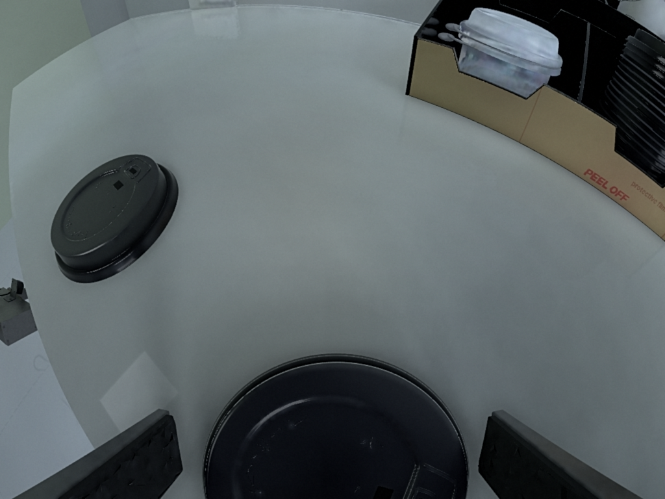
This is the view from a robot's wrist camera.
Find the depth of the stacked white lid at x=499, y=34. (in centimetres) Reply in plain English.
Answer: The stacked white lid at x=499, y=34 lies at roughly 15.4 cm from the camera.
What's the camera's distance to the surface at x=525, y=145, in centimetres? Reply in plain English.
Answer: The surface at x=525, y=145 lies at roughly 18.4 cm from the camera.
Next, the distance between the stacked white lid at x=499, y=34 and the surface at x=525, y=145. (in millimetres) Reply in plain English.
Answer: A straight line from the stacked white lid at x=499, y=34 to the surface at x=525, y=145 would be 84 mm long.
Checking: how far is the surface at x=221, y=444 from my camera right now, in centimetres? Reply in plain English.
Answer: The depth of the surface at x=221, y=444 is 7.3 cm.
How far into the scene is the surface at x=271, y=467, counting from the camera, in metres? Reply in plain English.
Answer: The surface at x=271, y=467 appears at a camera distance of 0.070 m.
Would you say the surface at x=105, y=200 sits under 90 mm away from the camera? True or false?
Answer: False
